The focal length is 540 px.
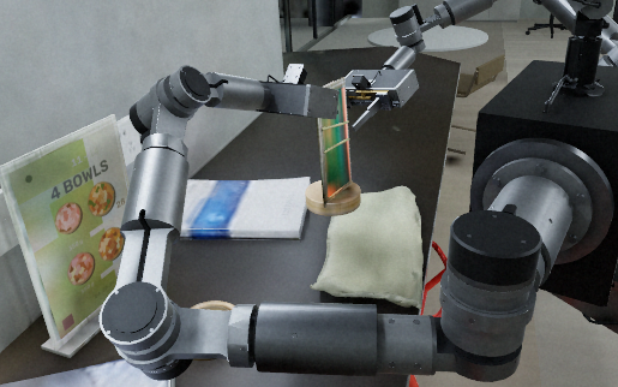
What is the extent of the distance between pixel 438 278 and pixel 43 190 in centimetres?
91.7

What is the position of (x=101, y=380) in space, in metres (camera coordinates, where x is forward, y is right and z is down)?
(0.760, -0.287, 0.258)

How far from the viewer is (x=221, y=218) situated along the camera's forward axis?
112.1cm

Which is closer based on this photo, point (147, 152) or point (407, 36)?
point (147, 152)

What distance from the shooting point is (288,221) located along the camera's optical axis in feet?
3.588

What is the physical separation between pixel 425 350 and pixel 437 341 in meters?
0.018

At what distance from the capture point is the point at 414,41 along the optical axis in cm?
119.3

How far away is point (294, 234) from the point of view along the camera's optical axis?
1.070m

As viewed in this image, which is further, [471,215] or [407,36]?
[407,36]

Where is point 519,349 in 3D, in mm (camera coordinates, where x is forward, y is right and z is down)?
(493, 191, 141)

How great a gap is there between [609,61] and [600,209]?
0.549 m

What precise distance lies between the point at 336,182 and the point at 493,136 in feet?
1.183

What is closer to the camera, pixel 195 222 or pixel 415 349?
pixel 415 349

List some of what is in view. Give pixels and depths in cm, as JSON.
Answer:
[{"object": "cream towel", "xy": [381, 255], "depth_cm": 99.5}]

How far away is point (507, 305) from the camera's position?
44.9 cm

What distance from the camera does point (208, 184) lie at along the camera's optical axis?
1.262 meters

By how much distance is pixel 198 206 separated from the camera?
1173 mm

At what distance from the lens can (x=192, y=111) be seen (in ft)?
2.157
